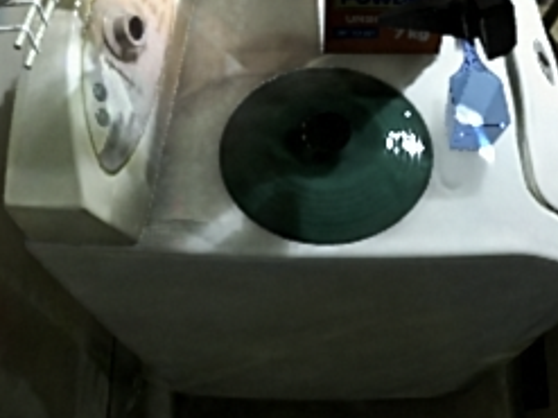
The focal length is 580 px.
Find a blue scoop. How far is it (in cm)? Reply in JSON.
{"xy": [484, 116], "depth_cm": 68.9}
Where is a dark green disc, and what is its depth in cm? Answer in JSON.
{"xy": [283, 136], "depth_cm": 66.1}
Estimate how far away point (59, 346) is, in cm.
106.0
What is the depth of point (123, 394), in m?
1.30
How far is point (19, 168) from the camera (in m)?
0.53
